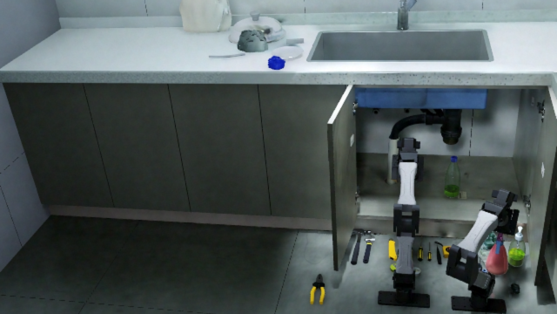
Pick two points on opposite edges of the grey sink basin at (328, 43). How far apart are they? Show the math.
Actual size ~ 74.5 cm
Edges: (312, 46), (490, 45)
Apparent size = sqrt((490 - 312)**2 + (46 - 45)**2) = 178 px
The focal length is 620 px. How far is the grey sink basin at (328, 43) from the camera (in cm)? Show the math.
Depth = focal length * actual size / apparent size = 620 * 74.5 / 178 = 259.5 cm
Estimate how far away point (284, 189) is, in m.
2.754
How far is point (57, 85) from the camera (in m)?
2.720
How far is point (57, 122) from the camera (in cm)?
281.8
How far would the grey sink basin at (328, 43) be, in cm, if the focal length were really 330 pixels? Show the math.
Depth = focal length * actual size / apparent size = 330 * 74.5 / 178 = 138.1 cm
